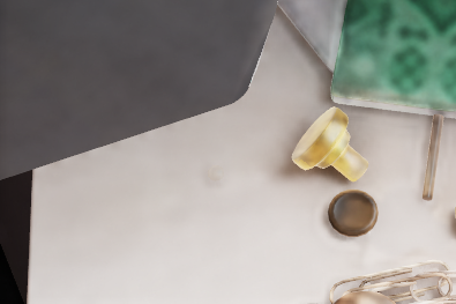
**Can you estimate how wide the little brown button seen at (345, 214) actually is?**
0.5 in

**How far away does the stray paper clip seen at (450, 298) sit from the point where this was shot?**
22.0 in

